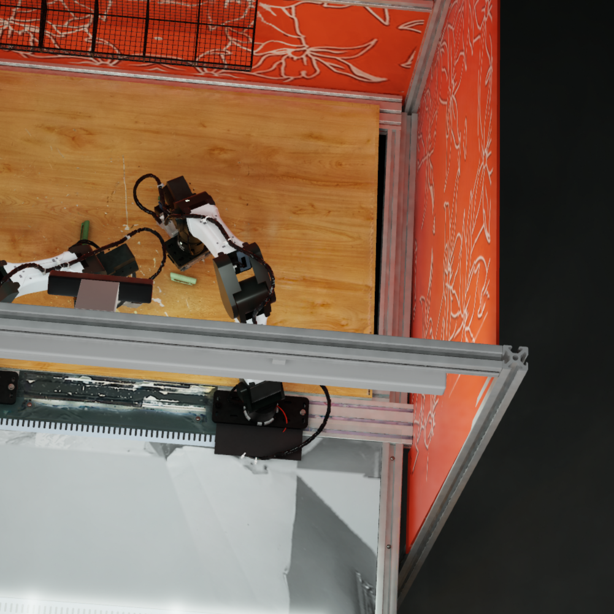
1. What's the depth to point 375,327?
3.96 meters
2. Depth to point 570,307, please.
4.81 meters
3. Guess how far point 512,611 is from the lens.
4.47 meters
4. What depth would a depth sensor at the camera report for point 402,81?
4.11 meters
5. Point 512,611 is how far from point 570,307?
0.84 meters
